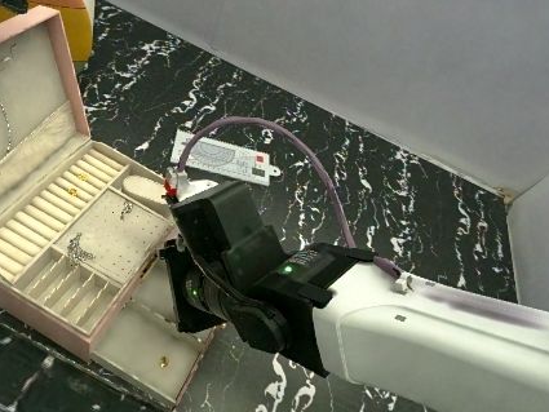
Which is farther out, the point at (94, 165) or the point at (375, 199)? the point at (375, 199)
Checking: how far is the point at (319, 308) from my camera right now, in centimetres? 23.0 cm
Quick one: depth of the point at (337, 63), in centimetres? 87.3 cm
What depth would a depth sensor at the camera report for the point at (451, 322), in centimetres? 19.9 cm
